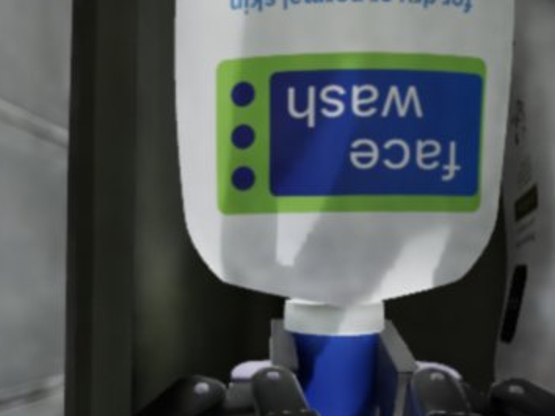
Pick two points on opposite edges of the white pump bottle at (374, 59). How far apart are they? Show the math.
Physical size ≈ 9.5 cm
Endpoints: (175, 59), (510, 59)
Size in pixels = 510 − 175 = 335 px
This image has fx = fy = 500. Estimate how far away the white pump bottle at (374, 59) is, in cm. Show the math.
Depth = focal length × physical size / size in pixels = 500 × 9.5 / 335 = 14.2 cm
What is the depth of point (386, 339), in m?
0.157
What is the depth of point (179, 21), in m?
0.144
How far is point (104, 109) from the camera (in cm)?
14.8
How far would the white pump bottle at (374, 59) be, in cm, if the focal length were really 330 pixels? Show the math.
Depth = focal length × physical size / size in pixels = 330 × 9.5 / 335 = 9.4 cm
